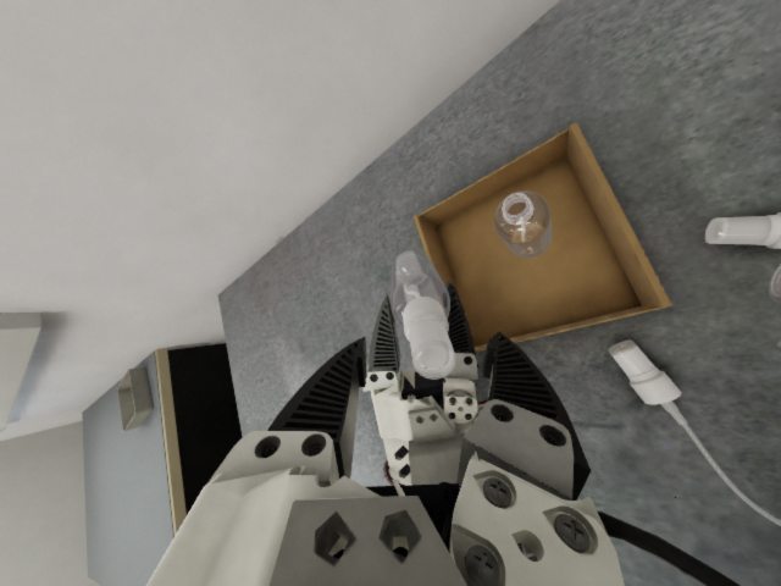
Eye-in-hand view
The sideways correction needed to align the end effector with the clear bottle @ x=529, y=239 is 9 cm to the right.
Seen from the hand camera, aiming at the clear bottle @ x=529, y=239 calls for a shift up.
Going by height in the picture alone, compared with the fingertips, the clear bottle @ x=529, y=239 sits higher.
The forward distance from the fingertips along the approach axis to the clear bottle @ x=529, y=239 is 8 cm.
